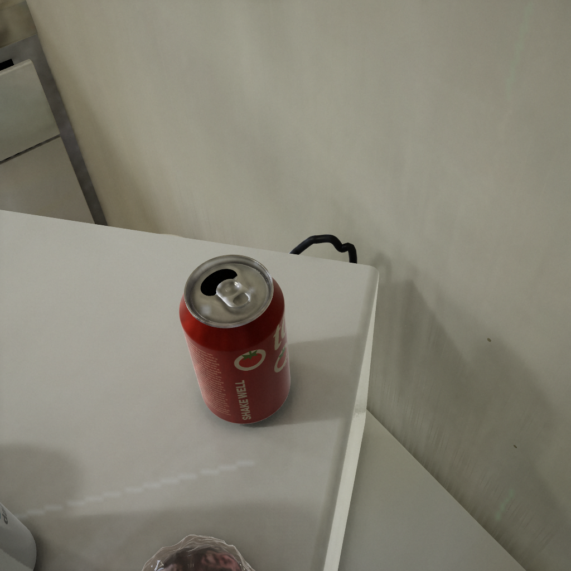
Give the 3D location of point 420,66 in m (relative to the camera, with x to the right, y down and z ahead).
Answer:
(0.088, -0.142, 0.442)

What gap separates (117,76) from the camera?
3.017ft

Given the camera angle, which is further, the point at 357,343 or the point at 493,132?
the point at 357,343

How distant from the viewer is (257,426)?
485 mm

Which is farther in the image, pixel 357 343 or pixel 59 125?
pixel 59 125

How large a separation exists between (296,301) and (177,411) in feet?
0.42

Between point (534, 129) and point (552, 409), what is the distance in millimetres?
240

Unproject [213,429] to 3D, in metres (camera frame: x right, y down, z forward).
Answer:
(-0.051, 0.102, 0.486)

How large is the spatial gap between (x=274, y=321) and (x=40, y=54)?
0.93 meters

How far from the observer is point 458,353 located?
59.8 centimetres

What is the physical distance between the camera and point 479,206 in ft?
1.54

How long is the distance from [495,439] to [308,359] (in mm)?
226

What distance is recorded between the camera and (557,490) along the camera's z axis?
592 millimetres

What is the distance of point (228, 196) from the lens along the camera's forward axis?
2.729 ft

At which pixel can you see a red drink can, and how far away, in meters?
(233, 309), 0.401 meters

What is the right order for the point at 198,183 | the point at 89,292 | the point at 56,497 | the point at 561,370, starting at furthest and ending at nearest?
the point at 198,183 > the point at 89,292 > the point at 561,370 > the point at 56,497

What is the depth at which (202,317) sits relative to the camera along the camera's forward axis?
1.317 feet

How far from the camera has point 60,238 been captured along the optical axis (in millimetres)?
602
